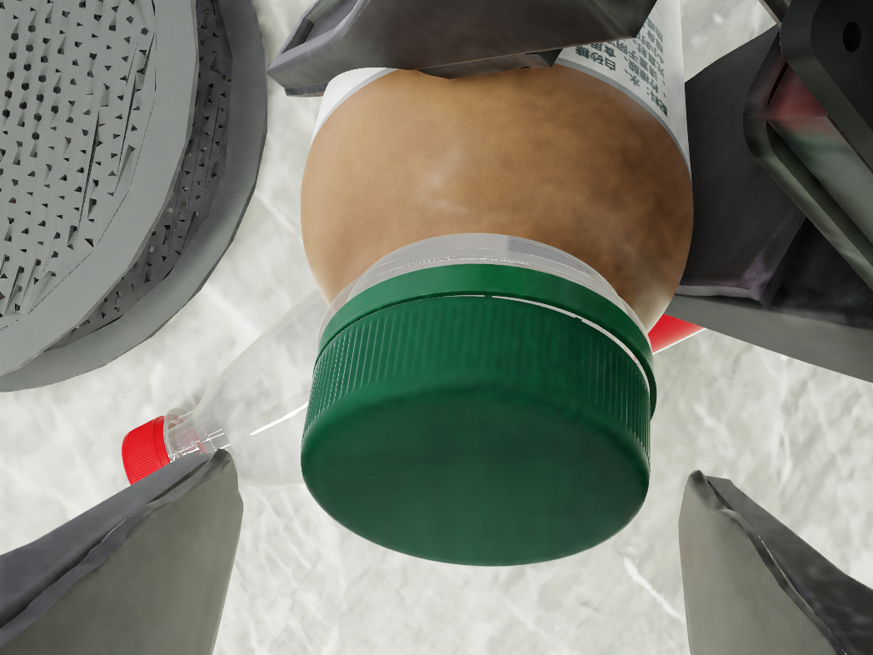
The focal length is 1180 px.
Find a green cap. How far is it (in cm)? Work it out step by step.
Location: (469, 424)
Edge pixels: (303, 430), (650, 430)
Apparent size = 650 - 303 = 347 px
Actual size ≈ 3.7 cm
Distance from the camera = focal length * actual size / apparent size = 1180 * 3.7 / 347 = 12.6 cm
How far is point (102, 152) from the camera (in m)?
0.329
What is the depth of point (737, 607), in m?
0.118
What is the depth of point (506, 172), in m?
0.133
